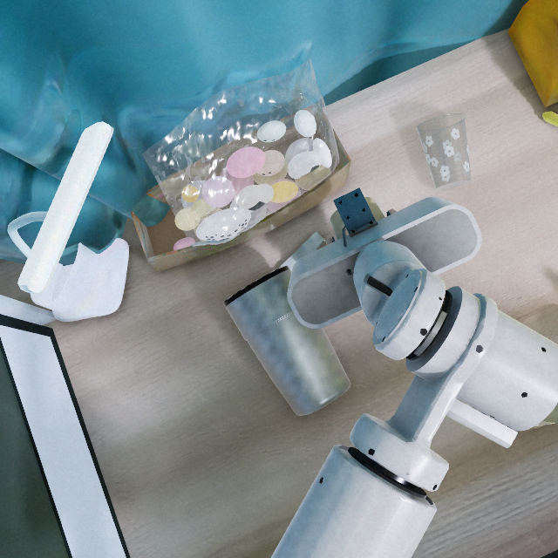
Could you check if the clear plastic bag at pixel (288,125) is closer to the camera than 2 metres?
[A] Yes
[B] No
-> [A] Yes
Could you check if the clear plastic cup at pixel (447,140) is closer to the camera than 0.5 metres?
[A] No
[B] Yes
-> [A] No
Could you check if pixel (460,385) is closer to the camera than 0.9 metres?
[A] No
[B] Yes
-> [B] Yes
Could you check if pixel (323,551) is closer to the camera than 0.3 metres?
[A] Yes
[B] No
-> [B] No
Could you check if pixel (358,527) is closer to the camera than 0.2 metres?
[A] No
[B] Yes
-> [A] No
